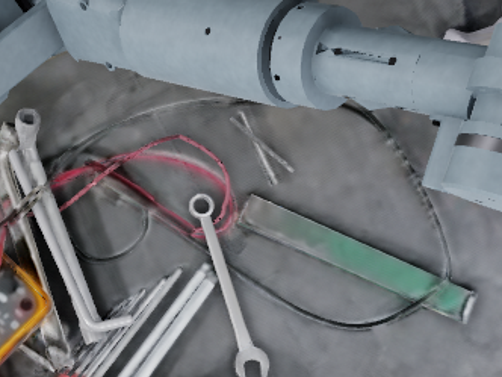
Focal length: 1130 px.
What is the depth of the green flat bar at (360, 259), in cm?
91.8
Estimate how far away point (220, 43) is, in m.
0.53
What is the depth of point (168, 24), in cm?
55.4
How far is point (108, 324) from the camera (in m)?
0.87
